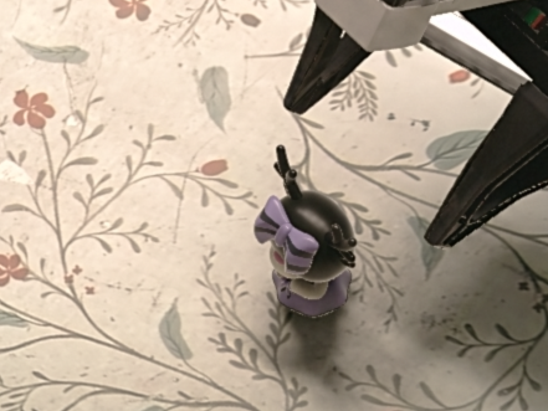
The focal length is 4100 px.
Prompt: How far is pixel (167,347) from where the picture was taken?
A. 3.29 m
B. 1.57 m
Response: B

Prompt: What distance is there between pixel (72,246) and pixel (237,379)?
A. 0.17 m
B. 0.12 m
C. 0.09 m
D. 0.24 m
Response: C

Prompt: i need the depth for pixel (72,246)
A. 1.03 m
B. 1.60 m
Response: B

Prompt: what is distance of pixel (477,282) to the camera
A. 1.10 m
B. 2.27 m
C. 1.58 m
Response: C

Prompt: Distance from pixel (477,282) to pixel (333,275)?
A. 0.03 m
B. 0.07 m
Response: B

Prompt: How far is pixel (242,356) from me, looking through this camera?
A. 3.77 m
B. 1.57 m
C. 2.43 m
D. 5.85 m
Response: B

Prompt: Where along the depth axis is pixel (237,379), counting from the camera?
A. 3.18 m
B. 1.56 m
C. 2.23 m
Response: B

